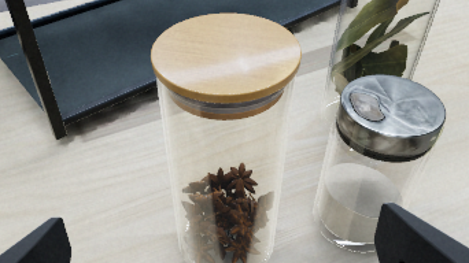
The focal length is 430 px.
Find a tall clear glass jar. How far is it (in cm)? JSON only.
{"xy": [228, 162], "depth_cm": 20.1}
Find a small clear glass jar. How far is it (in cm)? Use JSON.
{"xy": [350, 200], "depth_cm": 26.1}
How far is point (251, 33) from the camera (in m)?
0.206
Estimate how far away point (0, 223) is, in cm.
32.1
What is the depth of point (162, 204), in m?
0.328
